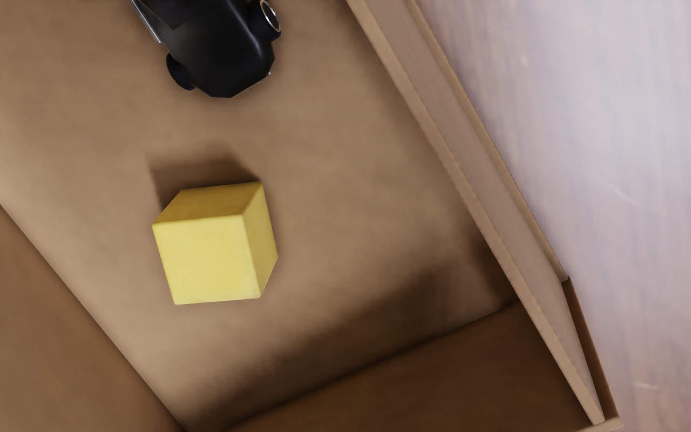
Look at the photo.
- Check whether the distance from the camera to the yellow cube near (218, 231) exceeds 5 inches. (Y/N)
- Y
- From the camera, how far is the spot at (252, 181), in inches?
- 8.4 inches or so.
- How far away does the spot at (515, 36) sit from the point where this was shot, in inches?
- Its depth is about 7.5 inches.
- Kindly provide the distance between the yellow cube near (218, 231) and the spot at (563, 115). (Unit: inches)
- Roughly 3.9 inches.
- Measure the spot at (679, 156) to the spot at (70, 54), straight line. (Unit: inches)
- They're about 6.9 inches apart.
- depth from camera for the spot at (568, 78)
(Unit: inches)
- It's 7.6 inches away.
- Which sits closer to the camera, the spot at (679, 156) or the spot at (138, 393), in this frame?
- The closer one is the spot at (679, 156).
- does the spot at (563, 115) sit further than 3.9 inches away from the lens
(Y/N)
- Y
